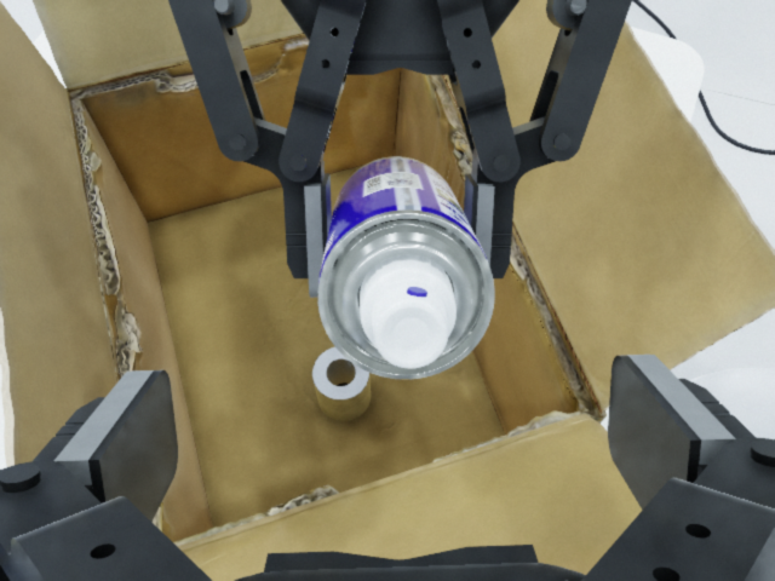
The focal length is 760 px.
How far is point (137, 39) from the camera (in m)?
0.477
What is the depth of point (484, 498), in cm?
33.9
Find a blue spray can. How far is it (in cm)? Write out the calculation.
Pixel: (390, 264)
Edges: (318, 310), (474, 233)
Span in the image = √((474 - 318)² + (310 - 233)²) = 174 px
True span ≈ 4.3 cm
Depth = focal length · true span / span in the image = 760 · 4.3 / 174 = 18.8 cm
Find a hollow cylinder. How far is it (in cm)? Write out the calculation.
Pixel: (331, 375)
Edges: (313, 384), (370, 384)
Span in the image = 370 - 313 = 57 px
True span ≈ 3.7 cm
Depth = focal length · true span / span in the image = 760 · 3.7 / 57 = 49.3 cm
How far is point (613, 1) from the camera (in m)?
0.215
